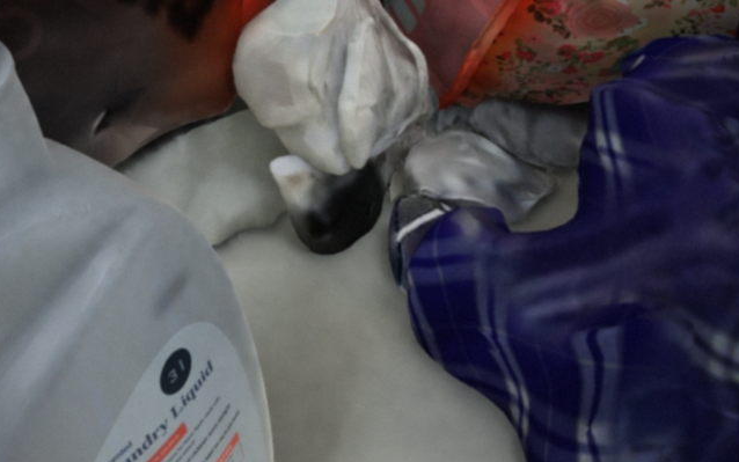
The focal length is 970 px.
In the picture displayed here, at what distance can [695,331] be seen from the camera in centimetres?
44.8

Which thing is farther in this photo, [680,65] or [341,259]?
[341,259]

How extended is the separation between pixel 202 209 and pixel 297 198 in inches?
2.53

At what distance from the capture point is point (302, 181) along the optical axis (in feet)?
1.977

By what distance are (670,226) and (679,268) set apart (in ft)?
0.066

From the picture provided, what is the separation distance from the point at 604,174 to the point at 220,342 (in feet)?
0.747

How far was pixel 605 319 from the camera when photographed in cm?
46.3

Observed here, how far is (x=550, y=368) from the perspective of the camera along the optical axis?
0.479 meters

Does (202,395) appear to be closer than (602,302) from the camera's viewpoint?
Yes

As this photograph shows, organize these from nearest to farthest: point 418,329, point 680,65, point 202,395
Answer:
point 202,395, point 680,65, point 418,329

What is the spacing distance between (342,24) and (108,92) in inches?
5.76

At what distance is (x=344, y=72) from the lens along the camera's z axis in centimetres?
56.4

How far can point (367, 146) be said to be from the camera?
1.923ft

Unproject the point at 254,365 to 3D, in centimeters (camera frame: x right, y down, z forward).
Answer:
(-4.6, 5.4, 39.0)

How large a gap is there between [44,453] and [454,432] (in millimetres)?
280

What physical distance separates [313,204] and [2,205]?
0.356 m

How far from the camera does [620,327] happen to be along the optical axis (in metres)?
0.455

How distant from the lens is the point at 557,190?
66.7 centimetres

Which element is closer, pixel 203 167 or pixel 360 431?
pixel 360 431

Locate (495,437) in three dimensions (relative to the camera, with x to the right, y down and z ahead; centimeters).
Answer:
(6.8, 11.1, 52.5)

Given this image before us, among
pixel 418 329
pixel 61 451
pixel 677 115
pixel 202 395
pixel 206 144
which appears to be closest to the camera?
pixel 61 451

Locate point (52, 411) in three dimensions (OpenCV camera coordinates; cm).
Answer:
(-9.4, 5.4, 28.9)

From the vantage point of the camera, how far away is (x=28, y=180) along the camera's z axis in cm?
27.4
